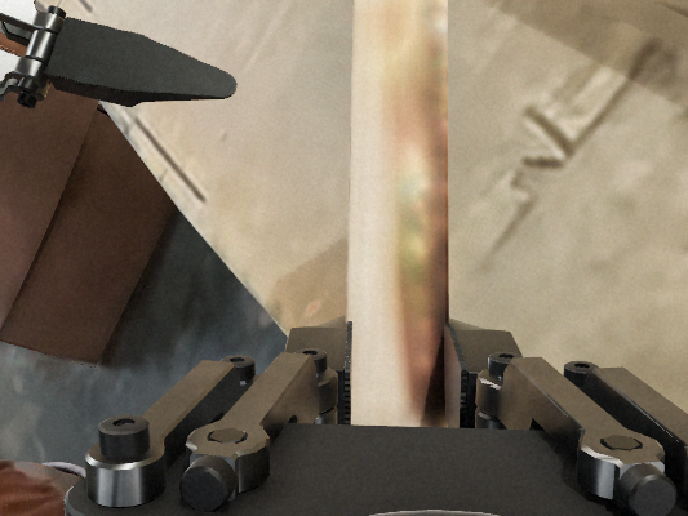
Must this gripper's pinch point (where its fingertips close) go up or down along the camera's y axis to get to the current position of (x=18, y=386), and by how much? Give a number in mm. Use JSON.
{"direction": "down", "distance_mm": 241}

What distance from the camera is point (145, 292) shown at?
5.571 ft

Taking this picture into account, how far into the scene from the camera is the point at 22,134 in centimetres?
143.9

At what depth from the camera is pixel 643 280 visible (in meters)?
0.29

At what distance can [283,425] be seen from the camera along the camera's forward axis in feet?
0.46

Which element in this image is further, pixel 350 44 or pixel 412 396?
pixel 350 44

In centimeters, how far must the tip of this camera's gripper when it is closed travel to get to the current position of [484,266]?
10.2

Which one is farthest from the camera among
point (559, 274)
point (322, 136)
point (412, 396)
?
point (322, 136)

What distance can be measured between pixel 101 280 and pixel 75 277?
49 mm

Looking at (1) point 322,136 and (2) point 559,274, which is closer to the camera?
(2) point 559,274

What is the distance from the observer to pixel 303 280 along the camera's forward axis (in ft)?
1.26

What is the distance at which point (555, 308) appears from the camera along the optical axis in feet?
1.01

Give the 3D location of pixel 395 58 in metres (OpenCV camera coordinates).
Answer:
(0.013, -0.048, 0.229)

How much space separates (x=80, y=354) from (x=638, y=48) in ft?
4.90

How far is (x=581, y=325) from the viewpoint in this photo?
11.87 inches

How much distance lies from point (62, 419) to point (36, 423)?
8.5cm

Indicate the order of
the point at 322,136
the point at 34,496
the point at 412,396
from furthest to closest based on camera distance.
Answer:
the point at 34,496, the point at 322,136, the point at 412,396

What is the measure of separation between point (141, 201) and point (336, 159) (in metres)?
1.29

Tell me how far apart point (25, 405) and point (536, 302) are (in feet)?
5.66

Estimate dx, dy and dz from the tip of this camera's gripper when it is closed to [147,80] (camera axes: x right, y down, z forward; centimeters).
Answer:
(-7.5, -7.3, 6.1)

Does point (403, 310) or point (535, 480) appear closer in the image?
point (535, 480)

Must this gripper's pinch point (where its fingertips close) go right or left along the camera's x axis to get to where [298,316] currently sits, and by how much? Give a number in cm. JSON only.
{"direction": "left", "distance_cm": 3.1}

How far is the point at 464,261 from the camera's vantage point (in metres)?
0.34

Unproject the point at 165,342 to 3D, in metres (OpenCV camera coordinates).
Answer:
(-0.308, 0.146, 1.631)

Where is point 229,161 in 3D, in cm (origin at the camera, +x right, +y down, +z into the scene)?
(-5.3, -4.4, 43.1)

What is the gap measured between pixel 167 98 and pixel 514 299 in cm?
13.3

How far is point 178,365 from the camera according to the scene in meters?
1.60
